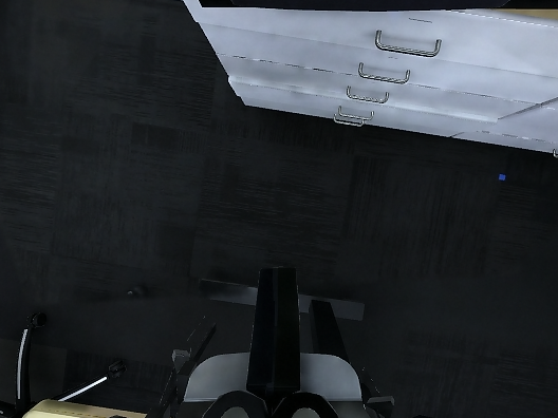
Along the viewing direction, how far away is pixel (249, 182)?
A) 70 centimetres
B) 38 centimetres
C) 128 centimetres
C) 128 centimetres
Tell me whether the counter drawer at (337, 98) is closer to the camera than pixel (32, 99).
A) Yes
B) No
A) Yes
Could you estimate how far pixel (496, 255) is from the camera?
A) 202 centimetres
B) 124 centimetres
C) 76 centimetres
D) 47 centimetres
B) 124 centimetres
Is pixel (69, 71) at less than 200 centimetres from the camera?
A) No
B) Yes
B) Yes
